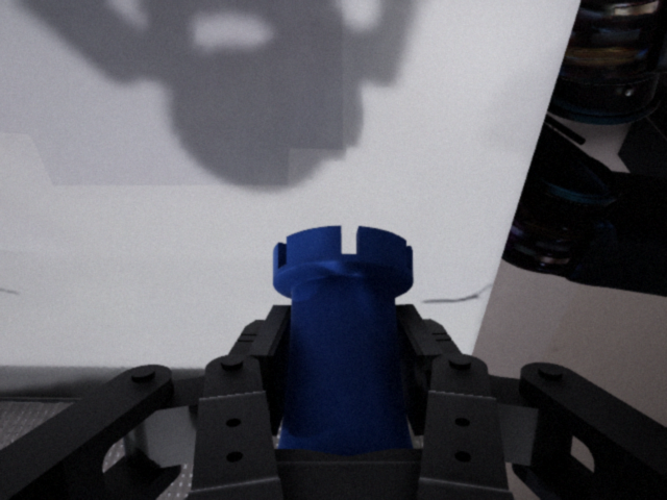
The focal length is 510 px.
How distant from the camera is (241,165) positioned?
208 millimetres

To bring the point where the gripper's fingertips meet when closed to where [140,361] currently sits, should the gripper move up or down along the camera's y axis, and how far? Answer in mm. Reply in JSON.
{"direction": "down", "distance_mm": 39}

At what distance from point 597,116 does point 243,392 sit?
1.419 ft

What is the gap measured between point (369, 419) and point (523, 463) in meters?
0.04

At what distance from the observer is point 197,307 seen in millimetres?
270

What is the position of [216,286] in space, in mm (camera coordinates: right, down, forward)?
(-59, 19, 258)

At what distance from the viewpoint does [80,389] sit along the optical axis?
0.33m

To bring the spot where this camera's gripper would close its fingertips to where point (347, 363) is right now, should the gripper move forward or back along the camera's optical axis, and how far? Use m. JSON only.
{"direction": "back", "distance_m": 0.029}

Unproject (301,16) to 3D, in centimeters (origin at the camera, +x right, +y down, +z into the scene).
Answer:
(-1.0, -7.7, 16.8)

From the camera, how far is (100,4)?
0.549 ft

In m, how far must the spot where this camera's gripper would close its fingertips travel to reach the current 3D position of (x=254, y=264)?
0.10

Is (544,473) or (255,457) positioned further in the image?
(544,473)

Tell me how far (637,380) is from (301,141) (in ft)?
5.84

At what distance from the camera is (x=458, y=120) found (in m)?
0.19

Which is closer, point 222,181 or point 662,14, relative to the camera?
point 222,181

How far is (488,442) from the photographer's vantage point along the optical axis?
0.261 feet

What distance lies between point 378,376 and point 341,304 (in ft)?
0.07

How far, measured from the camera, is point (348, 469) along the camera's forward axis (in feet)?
0.27

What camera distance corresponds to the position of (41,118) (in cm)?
19.6

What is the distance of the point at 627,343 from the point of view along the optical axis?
4.885ft

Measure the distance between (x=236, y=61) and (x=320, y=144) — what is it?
4.4 cm

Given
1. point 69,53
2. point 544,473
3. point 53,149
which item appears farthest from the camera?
point 53,149

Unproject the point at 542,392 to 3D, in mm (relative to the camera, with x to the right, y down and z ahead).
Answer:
(42, 29, 103)

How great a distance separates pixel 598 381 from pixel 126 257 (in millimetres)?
1724

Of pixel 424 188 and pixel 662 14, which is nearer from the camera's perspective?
pixel 424 188

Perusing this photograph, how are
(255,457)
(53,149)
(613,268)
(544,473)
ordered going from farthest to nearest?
1. (613,268)
2. (53,149)
3. (544,473)
4. (255,457)

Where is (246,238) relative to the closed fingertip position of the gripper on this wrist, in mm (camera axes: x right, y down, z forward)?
(-43, -33, 81)
